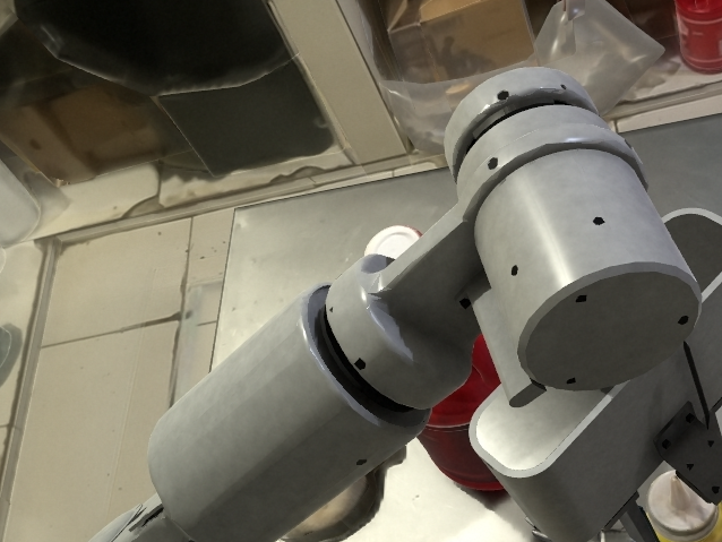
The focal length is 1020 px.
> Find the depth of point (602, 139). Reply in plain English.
Point (602, 139) sits about 32.8 centimeters away.
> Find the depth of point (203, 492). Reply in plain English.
Point (203, 492) sits about 39.2 centimeters away.
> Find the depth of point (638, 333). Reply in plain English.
Point (638, 333) sits about 31.4 centimeters away.
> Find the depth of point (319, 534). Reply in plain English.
Point (319, 534) sits about 95.3 centimeters away.
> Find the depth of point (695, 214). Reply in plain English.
Point (695, 214) sits about 49.3 centimeters away.
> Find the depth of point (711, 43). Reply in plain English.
Point (711, 43) sits about 201.0 centimeters away.
